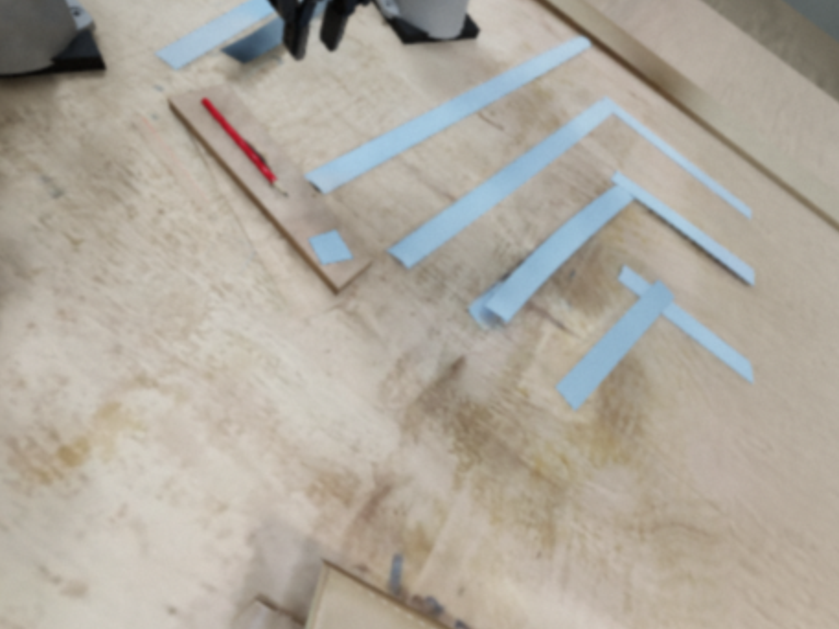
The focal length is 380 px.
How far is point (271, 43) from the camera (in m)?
0.524
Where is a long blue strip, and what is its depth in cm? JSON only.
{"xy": [457, 216], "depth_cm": 51.0}
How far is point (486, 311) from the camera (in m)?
0.466
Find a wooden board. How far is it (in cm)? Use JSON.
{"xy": [295, 219], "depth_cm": 42.1}
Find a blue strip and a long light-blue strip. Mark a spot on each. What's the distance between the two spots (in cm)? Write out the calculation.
Blue strip: pixel (747, 273), depth ~ 64.5 cm
Long light-blue strip: pixel (567, 243), depth ~ 54.9 cm
Offset across the image ~ 35.6 cm
Depth offset = 64.5 - 54.9 = 9.6 cm
Straight-line distance = sqrt(offset across the image**2 + depth offset**2) = sqrt(35.6**2 + 9.6**2) = 36.9 cm
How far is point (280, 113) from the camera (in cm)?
50.2
